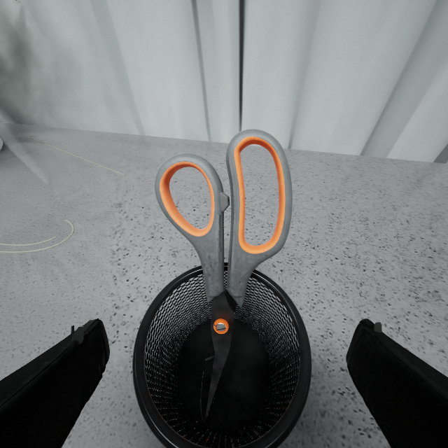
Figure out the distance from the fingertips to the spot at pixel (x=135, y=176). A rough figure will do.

about 36 cm

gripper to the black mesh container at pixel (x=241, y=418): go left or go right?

right

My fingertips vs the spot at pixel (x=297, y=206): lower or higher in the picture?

lower

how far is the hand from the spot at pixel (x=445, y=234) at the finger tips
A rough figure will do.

about 36 cm

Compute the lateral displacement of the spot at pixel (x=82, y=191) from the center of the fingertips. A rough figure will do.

left by 24 cm

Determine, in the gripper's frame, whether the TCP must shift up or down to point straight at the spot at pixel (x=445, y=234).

down

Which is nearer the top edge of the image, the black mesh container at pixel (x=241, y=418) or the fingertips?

the fingertips

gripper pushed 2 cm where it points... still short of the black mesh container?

yep

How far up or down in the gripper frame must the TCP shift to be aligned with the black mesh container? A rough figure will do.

down by 12 cm

